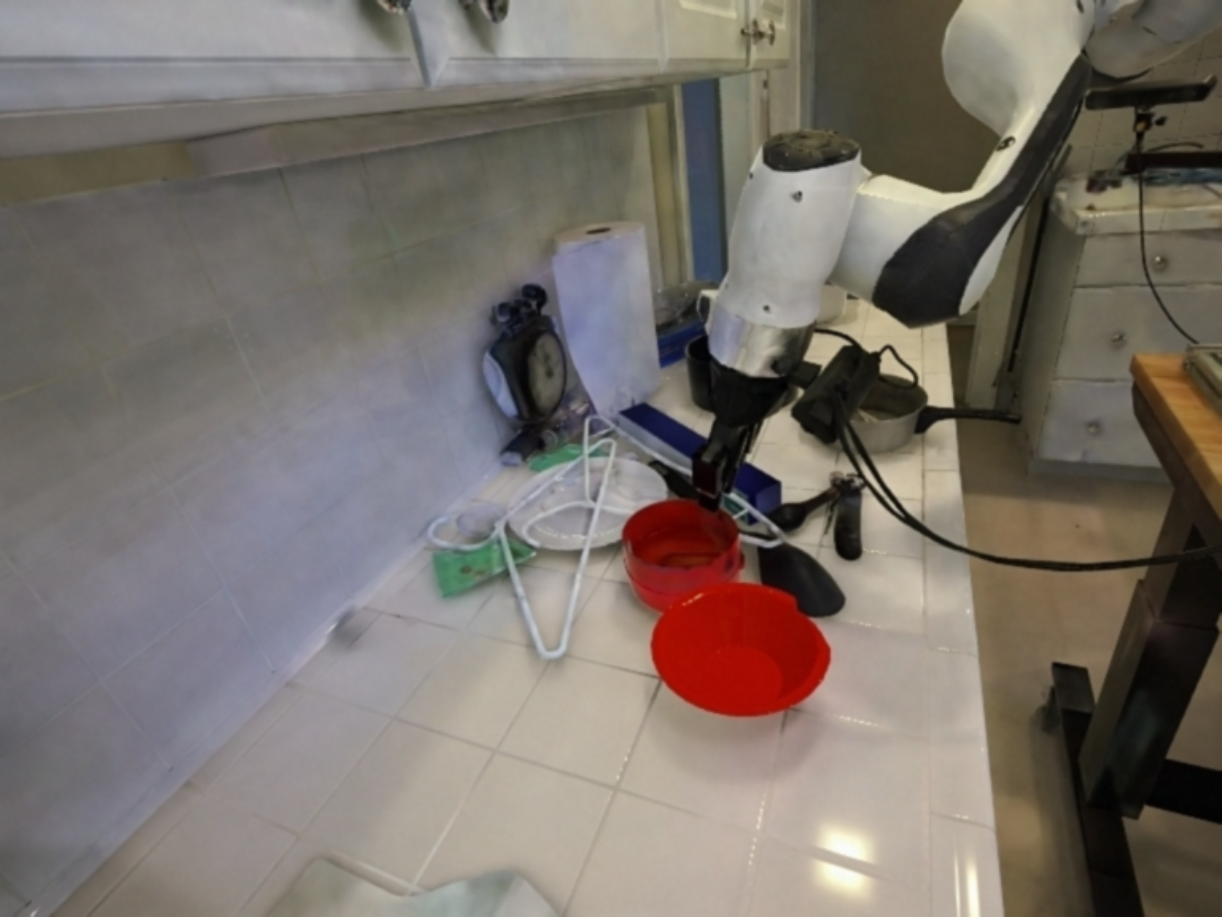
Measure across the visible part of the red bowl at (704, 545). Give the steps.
True size: about 12.3 cm
Opposite edges: (627, 571), (737, 525)
Size in pixels = sqrt((737 - 627)^2 + (571 - 525)^2) = 119 px
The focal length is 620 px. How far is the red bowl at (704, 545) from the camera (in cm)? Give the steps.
Distance = focal length * true size / size in pixels = 620 * 12.3 / 119 = 64.1 cm
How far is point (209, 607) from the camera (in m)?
0.562
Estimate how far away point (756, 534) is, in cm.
68.9
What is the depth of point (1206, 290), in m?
1.766
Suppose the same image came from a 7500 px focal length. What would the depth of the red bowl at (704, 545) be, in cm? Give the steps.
Distance = focal length * true size / size in pixels = 7500 * 12.3 / 119 = 775.2 cm
